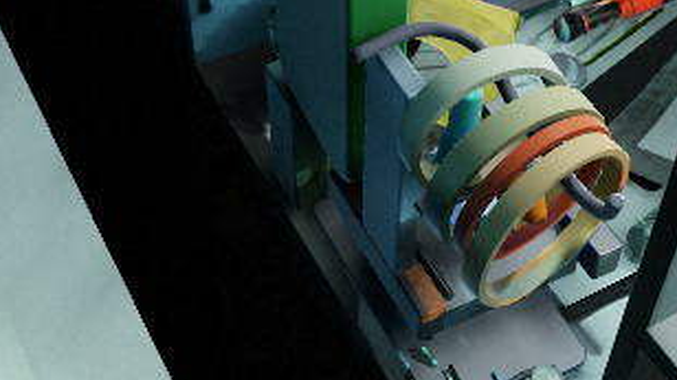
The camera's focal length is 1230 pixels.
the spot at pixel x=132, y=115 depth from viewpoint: 101.0 cm
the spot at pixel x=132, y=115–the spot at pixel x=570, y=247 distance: 58.7 cm
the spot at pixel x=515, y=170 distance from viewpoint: 43.2 cm
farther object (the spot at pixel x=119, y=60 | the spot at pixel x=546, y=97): the spot at pixel x=119, y=60
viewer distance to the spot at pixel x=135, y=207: 120.2 cm
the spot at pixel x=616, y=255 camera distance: 57.1 cm
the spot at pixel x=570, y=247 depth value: 49.2 cm
